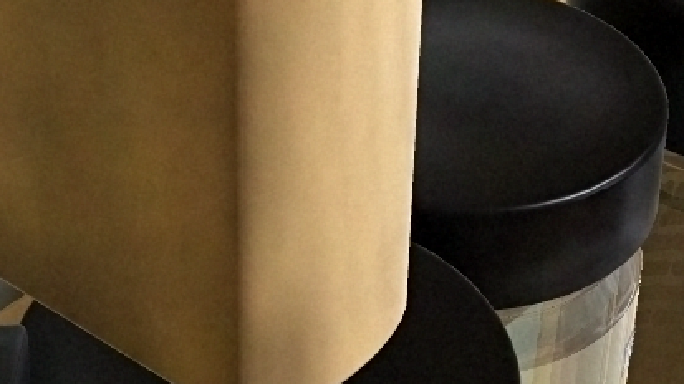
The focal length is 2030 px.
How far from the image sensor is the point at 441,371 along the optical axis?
0.19 meters

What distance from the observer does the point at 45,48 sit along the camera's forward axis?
0.387 ft

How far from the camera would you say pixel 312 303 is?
0.12m

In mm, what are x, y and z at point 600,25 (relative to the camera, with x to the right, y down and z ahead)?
(30, -19, 233)

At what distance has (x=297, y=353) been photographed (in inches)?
4.77

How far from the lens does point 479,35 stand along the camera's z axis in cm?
23.1

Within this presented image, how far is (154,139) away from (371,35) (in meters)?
0.01

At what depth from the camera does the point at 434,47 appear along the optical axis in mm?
229

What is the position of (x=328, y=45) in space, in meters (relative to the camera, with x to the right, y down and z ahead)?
(-0.001, -0.008, 0.110)

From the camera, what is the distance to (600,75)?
225mm

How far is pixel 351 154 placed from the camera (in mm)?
116

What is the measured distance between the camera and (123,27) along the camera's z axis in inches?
4.42

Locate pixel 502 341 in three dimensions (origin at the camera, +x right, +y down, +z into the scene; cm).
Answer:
(1.5, 1.4, 19.1)
